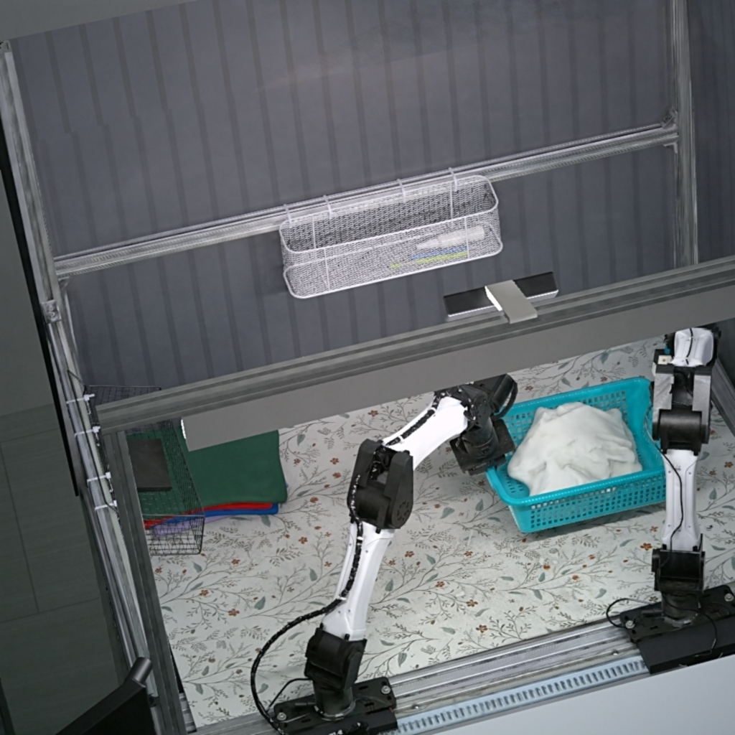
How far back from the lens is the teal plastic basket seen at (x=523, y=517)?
4.41 metres
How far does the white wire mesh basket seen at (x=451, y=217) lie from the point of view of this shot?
4.64 metres
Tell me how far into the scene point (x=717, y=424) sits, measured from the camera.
4.70 metres
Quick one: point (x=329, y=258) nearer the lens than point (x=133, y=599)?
no
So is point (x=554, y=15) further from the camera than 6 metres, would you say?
no
